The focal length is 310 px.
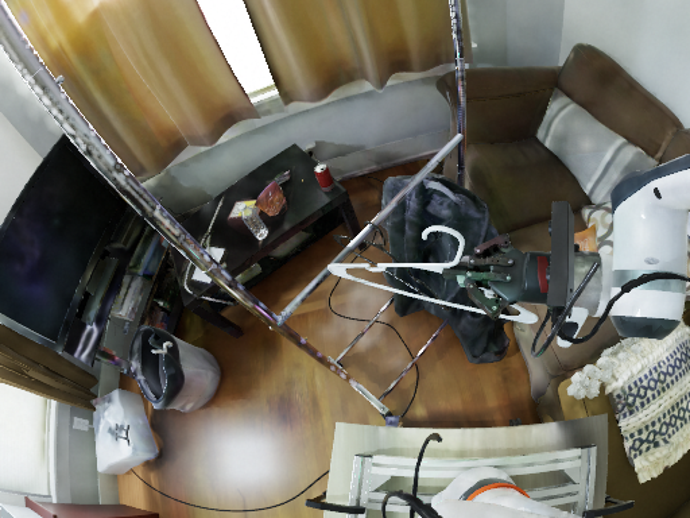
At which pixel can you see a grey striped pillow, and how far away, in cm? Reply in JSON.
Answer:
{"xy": [588, 135], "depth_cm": 94.9}

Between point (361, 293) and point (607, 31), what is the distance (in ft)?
6.495

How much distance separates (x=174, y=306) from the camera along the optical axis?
180.3 cm

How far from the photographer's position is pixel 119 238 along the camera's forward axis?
55.64 inches

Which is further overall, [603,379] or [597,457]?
[603,379]

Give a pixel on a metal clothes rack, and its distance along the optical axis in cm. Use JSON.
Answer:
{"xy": [57, 96], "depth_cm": 17.2}

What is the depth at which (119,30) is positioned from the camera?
81.9 centimetres

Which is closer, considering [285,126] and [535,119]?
[535,119]

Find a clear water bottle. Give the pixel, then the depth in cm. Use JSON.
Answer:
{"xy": [260, 227], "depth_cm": 127.6}

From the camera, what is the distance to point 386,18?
1.094 m

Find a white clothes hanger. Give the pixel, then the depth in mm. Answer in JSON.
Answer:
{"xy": [440, 267], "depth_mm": 451}

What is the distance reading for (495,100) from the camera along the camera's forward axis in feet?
3.963

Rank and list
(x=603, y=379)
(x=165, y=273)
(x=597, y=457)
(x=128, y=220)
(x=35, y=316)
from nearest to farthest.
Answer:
(x=597, y=457) → (x=603, y=379) → (x=35, y=316) → (x=128, y=220) → (x=165, y=273)

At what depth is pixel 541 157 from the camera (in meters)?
1.185

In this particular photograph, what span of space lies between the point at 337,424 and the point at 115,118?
1.609m

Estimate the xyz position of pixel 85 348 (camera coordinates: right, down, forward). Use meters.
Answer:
(-1.359, 0.469, 1.171)

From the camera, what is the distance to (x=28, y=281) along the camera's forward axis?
0.932 meters

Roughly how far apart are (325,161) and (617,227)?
1834 millimetres

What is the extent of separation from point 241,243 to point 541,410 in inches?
59.11

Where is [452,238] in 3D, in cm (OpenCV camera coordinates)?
(32.9, -6.4, 91.1)

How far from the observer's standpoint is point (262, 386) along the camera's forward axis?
142.3cm
